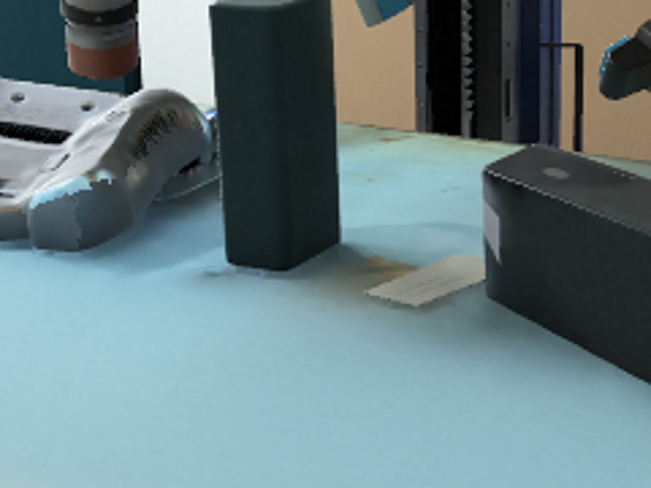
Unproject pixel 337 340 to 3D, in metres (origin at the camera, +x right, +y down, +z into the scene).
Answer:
(0.005, 0.038, 0.560)

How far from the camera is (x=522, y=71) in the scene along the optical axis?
1.418 metres

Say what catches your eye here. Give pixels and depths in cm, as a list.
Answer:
- dark tall box (297, 201): 62.7 cm
- small paper card (427, 286): 60.4 cm

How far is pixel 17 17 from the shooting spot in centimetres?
235.1

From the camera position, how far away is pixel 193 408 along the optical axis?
50.8cm

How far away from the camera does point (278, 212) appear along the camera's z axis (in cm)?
62.2

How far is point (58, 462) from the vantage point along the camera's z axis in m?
0.476

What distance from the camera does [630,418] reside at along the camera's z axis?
1.578 ft

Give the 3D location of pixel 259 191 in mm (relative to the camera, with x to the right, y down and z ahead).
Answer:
(-29, -23, 622)

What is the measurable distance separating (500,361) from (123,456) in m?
0.146

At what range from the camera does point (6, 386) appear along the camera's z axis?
534 millimetres

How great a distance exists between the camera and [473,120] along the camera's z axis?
1.486 m

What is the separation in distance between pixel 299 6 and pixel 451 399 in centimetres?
19.7
